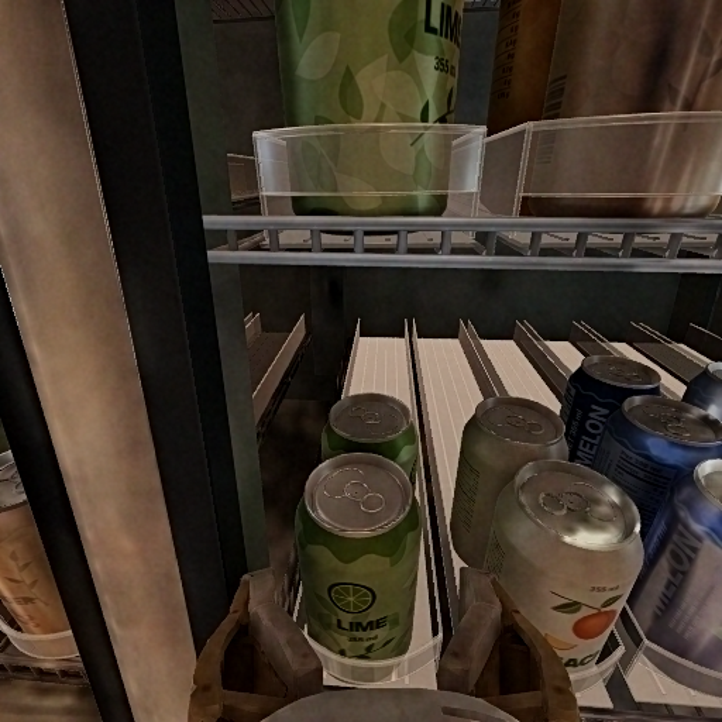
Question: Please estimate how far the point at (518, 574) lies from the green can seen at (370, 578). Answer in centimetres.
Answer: 7.2 cm

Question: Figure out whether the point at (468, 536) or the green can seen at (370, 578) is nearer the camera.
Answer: The green can seen at (370, 578)

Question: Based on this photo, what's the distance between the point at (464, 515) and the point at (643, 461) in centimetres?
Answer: 11.5 cm

